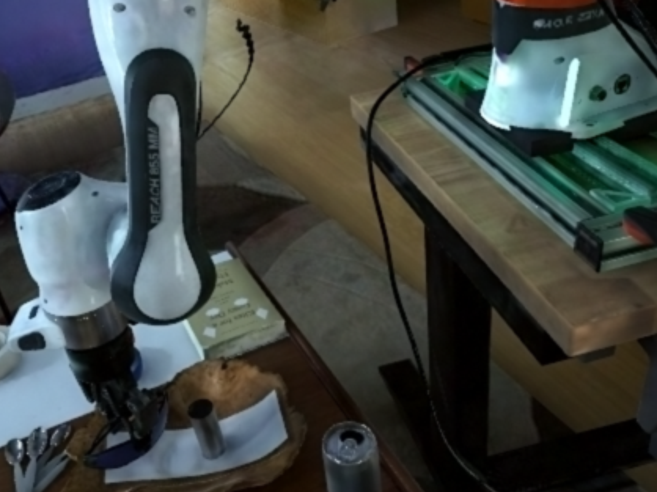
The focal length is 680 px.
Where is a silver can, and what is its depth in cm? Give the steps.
Location: (362, 464)
Edge pixels: (328, 491), (381, 486)
Size in pixels = √((381 - 328)² + (491 - 486)²) = 53 px
True size ≈ 5.5 cm
Depth = focal length · true size / size in pixels = 680 · 5.5 / 53 = 70.6 cm
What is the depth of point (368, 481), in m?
0.686
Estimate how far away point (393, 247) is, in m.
1.986
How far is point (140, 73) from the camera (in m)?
0.570
